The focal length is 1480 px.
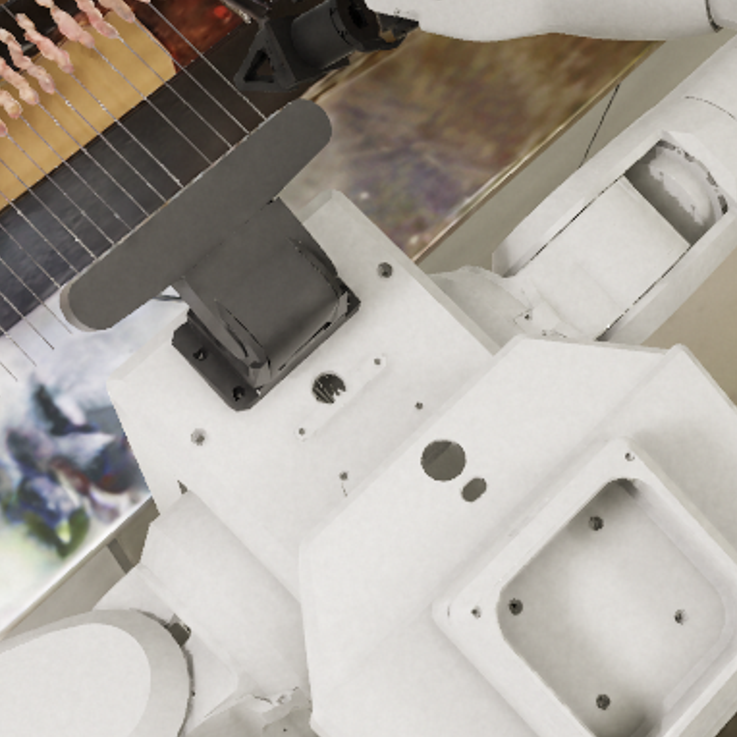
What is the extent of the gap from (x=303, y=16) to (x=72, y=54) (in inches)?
12.89

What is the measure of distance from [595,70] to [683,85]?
832 mm

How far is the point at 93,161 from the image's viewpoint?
157.1 centimetres

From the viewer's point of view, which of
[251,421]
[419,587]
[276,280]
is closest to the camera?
[419,587]

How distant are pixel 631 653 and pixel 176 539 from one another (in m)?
0.291

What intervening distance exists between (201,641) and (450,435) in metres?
0.222

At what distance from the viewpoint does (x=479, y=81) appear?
1.868 metres

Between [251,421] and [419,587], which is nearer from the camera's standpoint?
[419,587]

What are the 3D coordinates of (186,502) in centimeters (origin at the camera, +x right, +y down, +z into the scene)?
(-11.2, 8.2, 92.2)

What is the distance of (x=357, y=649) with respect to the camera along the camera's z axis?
0.740 m

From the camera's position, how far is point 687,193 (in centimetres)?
102.0

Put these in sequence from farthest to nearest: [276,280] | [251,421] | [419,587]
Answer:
[251,421], [276,280], [419,587]

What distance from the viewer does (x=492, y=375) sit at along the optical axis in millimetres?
793

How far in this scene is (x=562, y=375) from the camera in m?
0.790

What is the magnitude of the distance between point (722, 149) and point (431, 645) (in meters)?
0.454

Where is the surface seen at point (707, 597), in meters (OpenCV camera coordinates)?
(0.175, 0.118, 0.762)

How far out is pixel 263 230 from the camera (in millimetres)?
803

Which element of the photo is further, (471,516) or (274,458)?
(274,458)

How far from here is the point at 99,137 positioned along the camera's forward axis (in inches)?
60.75

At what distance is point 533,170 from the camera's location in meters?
1.981

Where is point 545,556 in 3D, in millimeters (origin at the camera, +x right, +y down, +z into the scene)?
(89, 95, 750)

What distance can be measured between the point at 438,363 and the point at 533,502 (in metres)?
0.142
